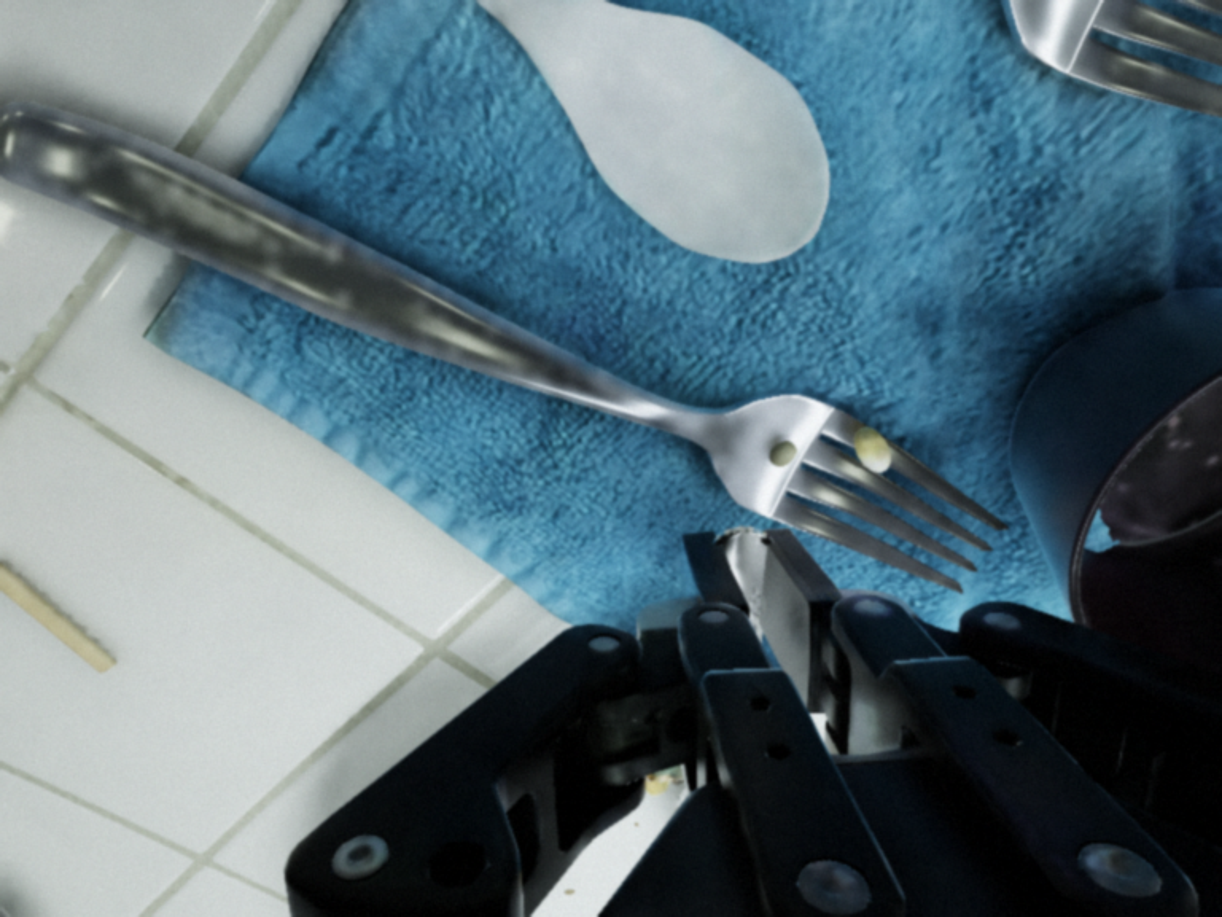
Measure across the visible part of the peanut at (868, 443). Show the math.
Real size ≈ 1.0 cm
Endpoints: (861, 428), (882, 470)
Apparent size = √((882 - 861)² + (470 - 428)²) = 47 px
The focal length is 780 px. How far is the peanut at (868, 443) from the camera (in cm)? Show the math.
Distance = focal length · real size / apparent size = 780 · 1.0 / 47 = 16.6 cm
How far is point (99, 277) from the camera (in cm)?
15.7
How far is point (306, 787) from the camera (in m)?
0.23
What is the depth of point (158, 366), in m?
0.17
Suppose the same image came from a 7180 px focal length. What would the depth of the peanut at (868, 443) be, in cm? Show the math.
Distance = focal length · real size / apparent size = 7180 · 1.0 / 47 = 152.8 cm
